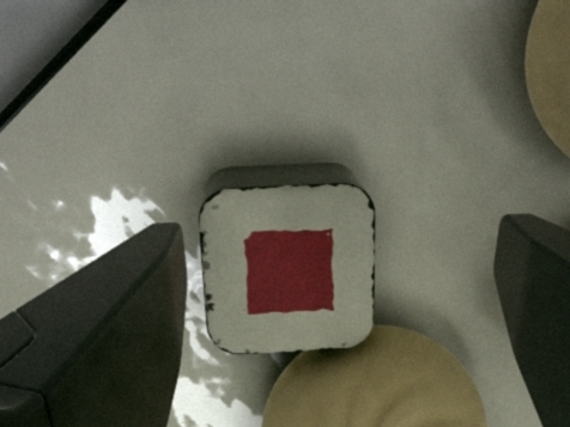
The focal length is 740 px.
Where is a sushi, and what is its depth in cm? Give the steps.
Position in the image: (296, 292)
Opposite edges: (284, 164), (292, 351)
Apparent size = √((292 − 284)² + (351 − 164)²) = 187 px
True size ≈ 4.7 cm
Depth = focal length × true size / apparent size = 740 × 4.7 / 187 = 18.6 cm
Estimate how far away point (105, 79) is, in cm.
17.8
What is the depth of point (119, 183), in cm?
18.9
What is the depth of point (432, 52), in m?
0.184
